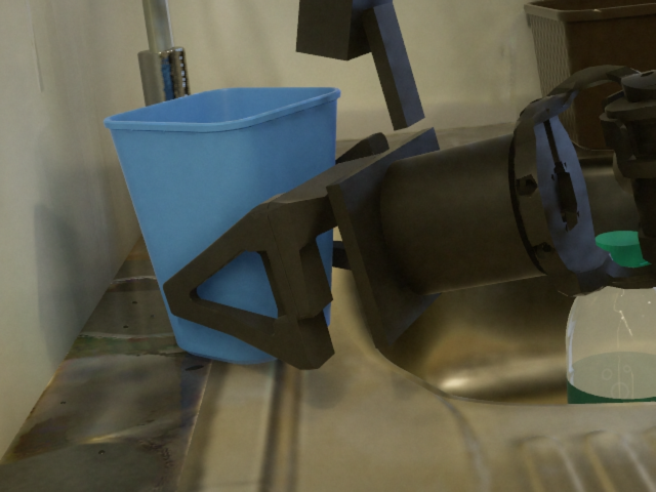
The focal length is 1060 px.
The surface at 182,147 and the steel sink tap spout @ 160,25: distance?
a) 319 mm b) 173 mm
b
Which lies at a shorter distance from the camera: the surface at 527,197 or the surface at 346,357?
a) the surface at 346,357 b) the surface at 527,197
b
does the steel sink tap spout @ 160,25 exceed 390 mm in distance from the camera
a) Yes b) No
a
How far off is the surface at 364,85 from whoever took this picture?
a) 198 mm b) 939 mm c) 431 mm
b
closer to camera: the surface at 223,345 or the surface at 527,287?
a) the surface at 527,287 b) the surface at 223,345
b
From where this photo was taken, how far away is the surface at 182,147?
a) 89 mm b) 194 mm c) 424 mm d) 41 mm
c
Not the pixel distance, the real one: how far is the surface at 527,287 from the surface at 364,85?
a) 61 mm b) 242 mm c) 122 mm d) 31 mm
b
